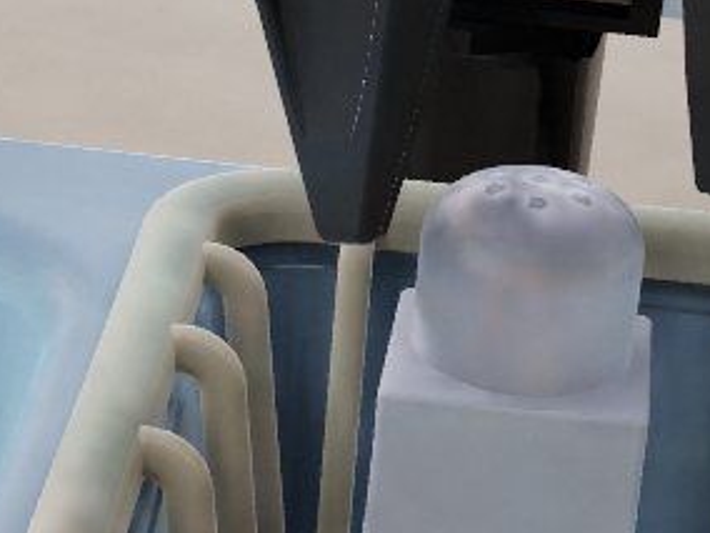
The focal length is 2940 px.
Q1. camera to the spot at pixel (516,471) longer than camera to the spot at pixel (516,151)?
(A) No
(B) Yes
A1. (A)

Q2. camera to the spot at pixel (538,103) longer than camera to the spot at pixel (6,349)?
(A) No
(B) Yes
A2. (B)

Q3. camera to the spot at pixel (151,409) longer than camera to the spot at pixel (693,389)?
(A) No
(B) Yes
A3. (A)

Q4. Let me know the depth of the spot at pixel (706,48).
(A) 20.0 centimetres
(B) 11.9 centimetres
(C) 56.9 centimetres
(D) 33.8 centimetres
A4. (D)

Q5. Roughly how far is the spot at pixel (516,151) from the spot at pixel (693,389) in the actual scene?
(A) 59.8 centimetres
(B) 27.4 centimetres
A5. (B)

